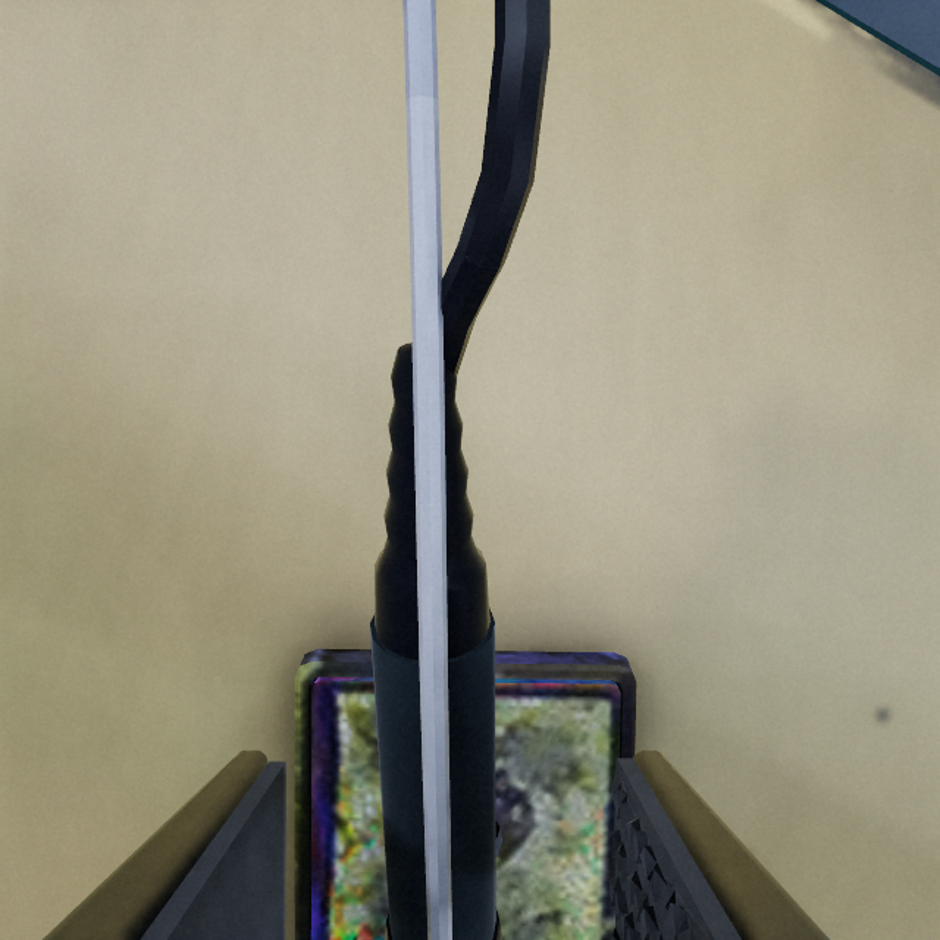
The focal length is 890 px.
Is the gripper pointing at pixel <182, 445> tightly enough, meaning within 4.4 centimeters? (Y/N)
N
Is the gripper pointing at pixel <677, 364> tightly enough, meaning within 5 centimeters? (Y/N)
N
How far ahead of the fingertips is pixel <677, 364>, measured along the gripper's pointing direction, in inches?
3.2
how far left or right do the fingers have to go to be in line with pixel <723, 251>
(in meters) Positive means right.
0.057
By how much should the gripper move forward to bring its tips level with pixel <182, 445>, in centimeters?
8.4
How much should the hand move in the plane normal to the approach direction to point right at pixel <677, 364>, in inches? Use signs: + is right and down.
1.9, -2.8
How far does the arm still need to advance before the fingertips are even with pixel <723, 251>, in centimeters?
8.0
